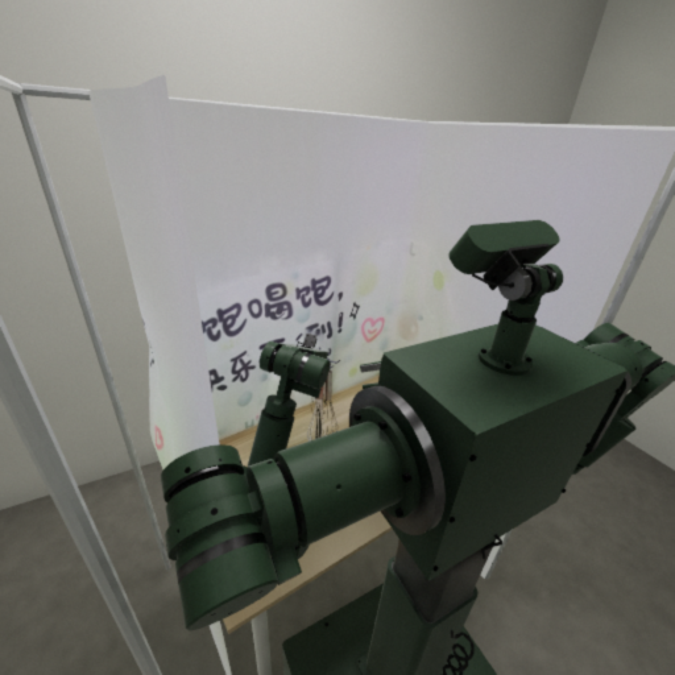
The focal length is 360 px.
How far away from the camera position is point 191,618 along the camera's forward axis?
31.4 centimetres

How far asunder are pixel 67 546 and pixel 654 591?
8.610 ft

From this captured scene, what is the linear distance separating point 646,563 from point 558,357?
1946 millimetres

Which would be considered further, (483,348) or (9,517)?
(9,517)

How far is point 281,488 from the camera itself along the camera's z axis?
38.1cm

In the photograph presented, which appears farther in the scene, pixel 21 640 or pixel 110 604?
pixel 21 640

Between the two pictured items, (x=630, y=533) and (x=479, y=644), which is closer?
(x=479, y=644)

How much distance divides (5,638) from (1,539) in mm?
470

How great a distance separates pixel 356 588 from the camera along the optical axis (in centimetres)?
155.1

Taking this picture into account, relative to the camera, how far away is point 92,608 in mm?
1437

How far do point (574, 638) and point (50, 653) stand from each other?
197.5 centimetres

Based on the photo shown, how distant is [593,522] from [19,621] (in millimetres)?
2596

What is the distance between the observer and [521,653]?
1387mm

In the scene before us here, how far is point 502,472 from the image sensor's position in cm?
46.2

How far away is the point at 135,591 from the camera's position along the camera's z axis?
1.497 metres

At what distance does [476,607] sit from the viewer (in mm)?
1515

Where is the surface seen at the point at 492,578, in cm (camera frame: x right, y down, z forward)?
(69.0, 107.2, 161.9)

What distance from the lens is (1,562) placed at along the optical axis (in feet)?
5.135

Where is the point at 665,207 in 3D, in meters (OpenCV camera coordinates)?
(0.751, -0.298, 0.833)

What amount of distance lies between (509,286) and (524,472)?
25.8cm

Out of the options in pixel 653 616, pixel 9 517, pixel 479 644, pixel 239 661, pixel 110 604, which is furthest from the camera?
pixel 9 517

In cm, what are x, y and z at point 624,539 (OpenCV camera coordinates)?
(142.9, 100.9, 181.2)

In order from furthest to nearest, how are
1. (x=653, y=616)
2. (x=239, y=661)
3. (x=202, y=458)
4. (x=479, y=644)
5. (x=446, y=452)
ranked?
(x=653, y=616), (x=479, y=644), (x=239, y=661), (x=446, y=452), (x=202, y=458)
